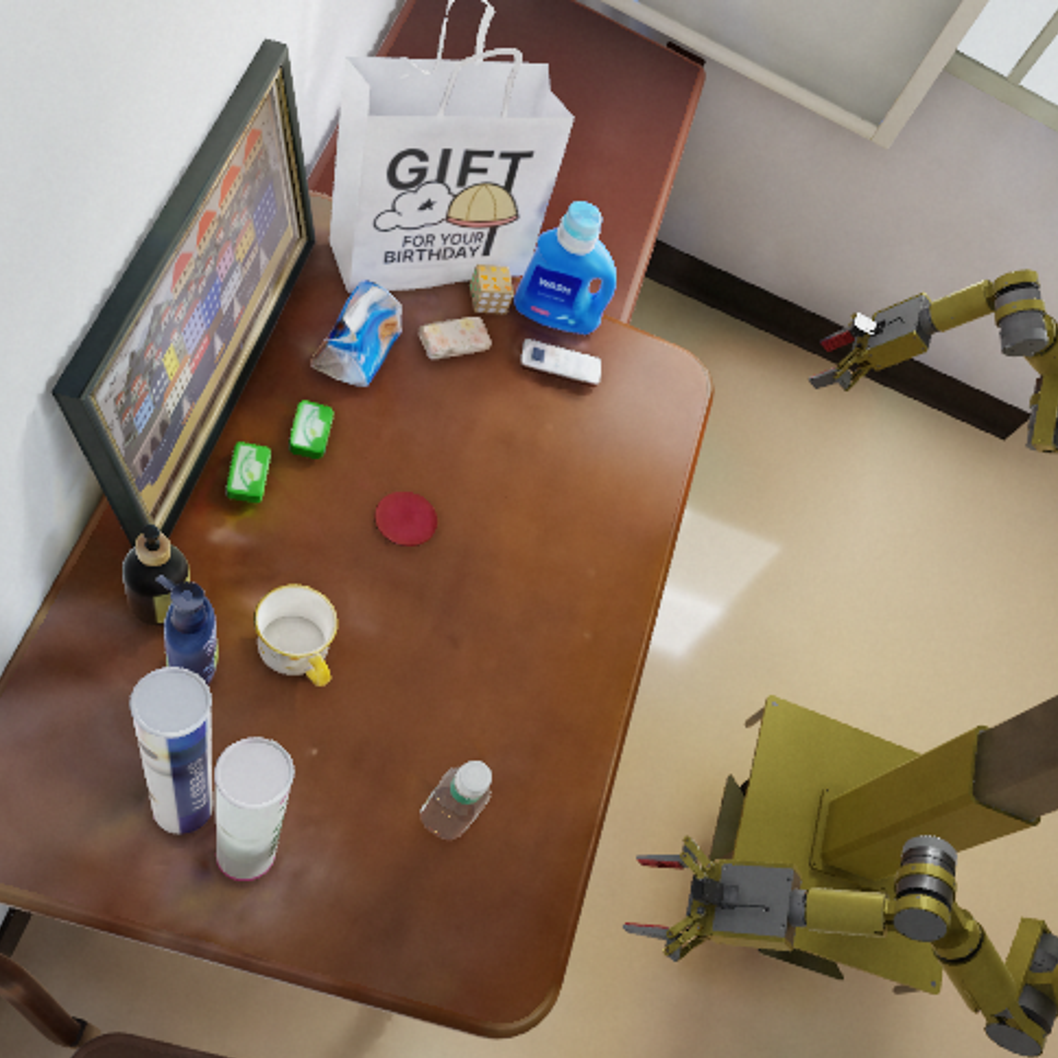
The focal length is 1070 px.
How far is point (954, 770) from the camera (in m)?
1.817
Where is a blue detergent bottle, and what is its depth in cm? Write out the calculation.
Pixel: (551, 302)
Edge pixels: (529, 263), (611, 298)
Size in pixels = √((611 − 529)² + (298 − 263)²) = 89 px
True size ≈ 14.5 cm
Distance from the camera = focal length × true size ÷ size in pixels = 1070 × 14.5 ÷ 89 = 174.3 cm
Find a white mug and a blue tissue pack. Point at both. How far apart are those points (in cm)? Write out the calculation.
White mug: at (304, 630), depth ≈ 148.4 cm
Blue tissue pack: at (355, 348), depth ≈ 160.9 cm
Gap in the image plane ≈ 42.5 cm
Depth gap = 160.9 − 148.4 = 12.5 cm
Distance = √(gap in the image plane² + depth gap²) = √(42.5² + 12.5²) = 44.3 cm
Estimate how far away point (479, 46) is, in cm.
151.3
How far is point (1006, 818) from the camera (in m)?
1.770
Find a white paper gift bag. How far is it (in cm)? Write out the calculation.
Pixel: (457, 173)
Edge pixels: (337, 139), (561, 158)
Size in pixels = √((561 − 337)² + (158 − 139)²) = 225 px
True size ≈ 32.7 cm
Distance from the camera = focal length × true size ÷ size in pixels = 1070 × 32.7 ÷ 225 = 155.5 cm
